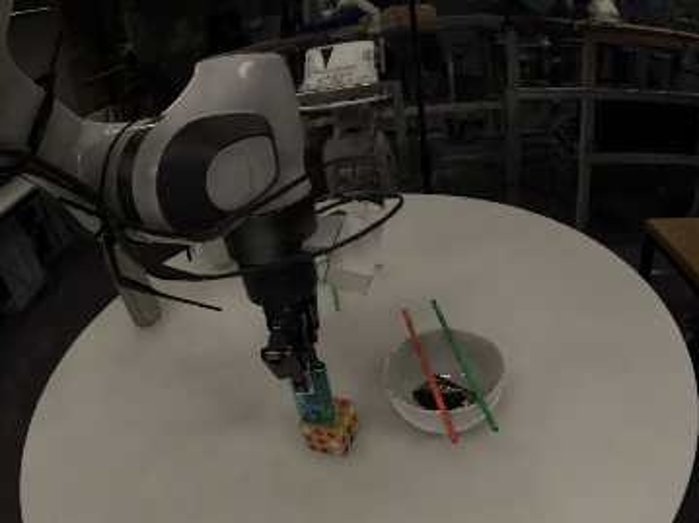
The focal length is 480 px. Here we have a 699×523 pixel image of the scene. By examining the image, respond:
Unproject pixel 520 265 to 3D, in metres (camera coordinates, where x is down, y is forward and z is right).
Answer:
(0.002, 0.898, 0.330)

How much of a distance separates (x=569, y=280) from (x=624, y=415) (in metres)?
0.34

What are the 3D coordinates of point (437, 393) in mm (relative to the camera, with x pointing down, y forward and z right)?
(149, 525, 98)

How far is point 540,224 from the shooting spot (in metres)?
1.04

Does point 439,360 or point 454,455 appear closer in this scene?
point 454,455

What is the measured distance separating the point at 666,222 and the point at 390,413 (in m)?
0.83

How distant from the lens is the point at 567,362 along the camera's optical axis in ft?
2.13

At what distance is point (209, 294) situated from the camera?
100.5cm

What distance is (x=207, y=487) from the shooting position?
22.42 inches

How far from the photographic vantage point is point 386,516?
1.610 feet

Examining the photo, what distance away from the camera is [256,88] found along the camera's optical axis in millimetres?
350

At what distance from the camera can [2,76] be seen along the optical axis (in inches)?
9.81

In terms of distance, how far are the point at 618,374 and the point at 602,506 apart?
0.757 ft

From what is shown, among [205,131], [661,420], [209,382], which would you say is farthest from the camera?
[209,382]

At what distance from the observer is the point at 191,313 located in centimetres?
95.1

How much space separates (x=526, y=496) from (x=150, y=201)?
48.1 cm

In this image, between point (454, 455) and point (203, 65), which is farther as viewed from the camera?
point (454, 455)

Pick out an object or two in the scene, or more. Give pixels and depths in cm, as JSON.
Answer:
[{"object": "blue-green bottle", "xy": [322, 417], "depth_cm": 54.6}]
